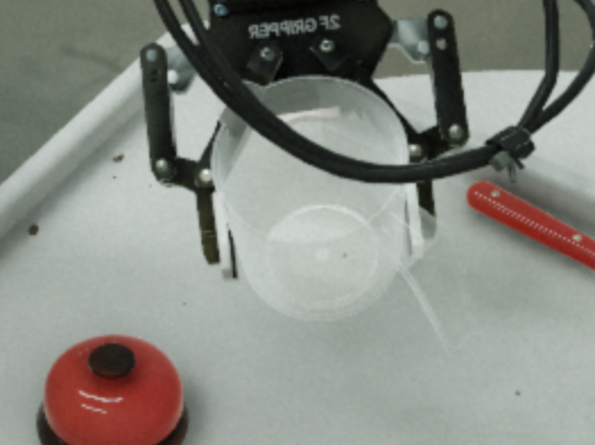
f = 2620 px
the red desk bell near (98,432) observed depth: 3.9 feet.
the spot at pixel (204,190) observed depth: 3.7 feet.
the spot at pixel (3,64) observed depth: 8.5 feet.
the spot at pixel (73,107) observed depth: 8.3 feet.
the spot at pixel (159,114) observed depth: 3.7 feet.
the spot at pixel (283,342) observed depth: 4.2 feet.
the spot at pixel (62,93) camera range: 8.4 feet.
depth at the spot at pixel (173,71): 3.7 feet.
